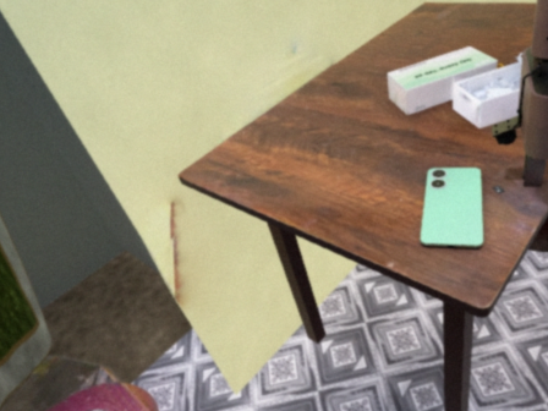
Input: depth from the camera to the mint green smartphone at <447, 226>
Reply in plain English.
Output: It's 54.8 cm away.
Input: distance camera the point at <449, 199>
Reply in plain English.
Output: Maybe 58.6 cm.
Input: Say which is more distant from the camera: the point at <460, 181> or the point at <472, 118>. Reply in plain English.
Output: The point at <472, 118>, by depth.
